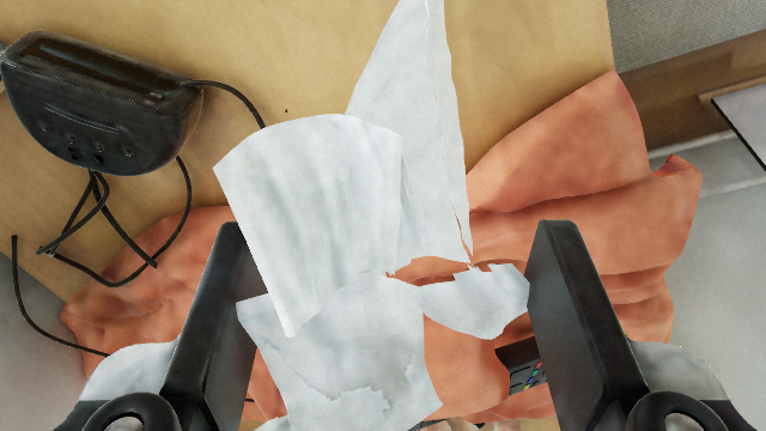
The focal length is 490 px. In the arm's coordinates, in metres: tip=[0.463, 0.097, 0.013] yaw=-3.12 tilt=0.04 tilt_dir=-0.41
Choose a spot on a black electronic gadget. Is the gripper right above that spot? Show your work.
Black electronic gadget: pixel (50, 97)
Spot straight below the gripper: (398, 107)
Offset right in the picture ~ -0.186 m
Offset up in the picture ~ -0.047 m (measured in the arm's xy plane; from this camera angle, the point appears above the landing spot)
Picture right, in the arm's axes = (cos(yaw), sin(yaw)) = (cos(-3.12), sin(-3.12)) = (-1.000, -0.022)
Picture up, in the arm's axes = (-sin(yaw), cos(yaw)) = (0.022, -1.000)
Move = offset right * picture right + offset up * picture up = -0.186 * (-1.000, -0.022) + (-0.047) * (0.022, -1.000) = (0.185, 0.051) m
Goal = tip + move = (0.463, 0.097) + (0.185, 0.051) = (0.648, 0.148) m
Distance to move = sqrt(0.185**2 + 0.051**2) = 0.192 m
Lined up (within 0.02 m)? 0.192 >= 0.02, so no
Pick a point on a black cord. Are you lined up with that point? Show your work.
Black cord: pixel (92, 176)
Spot straight below the gripper: (398, 107)
Offset right in the picture ~ -0.203 m
Offset up in the picture ~ -0.117 m
Picture right, in the arm's axes = (cos(yaw), sin(yaw)) = (cos(-3.12), sin(-3.12)) = (-1.000, -0.022)
Picture up, in the arm's axes = (-sin(yaw), cos(yaw)) = (0.022, -1.000)
Move = offset right * picture right + offset up * picture up = -0.203 * (-1.000, -0.022) + (-0.117) * (0.022, -1.000) = (0.200, 0.121) m
Goal = tip + move = (0.463, 0.097) + (0.200, 0.121) = (0.663, 0.218) m
Distance to move = sqrt(0.200**2 + 0.121**2) = 0.234 m
Lined up (within 0.02 m)? 0.234 >= 0.02, so no
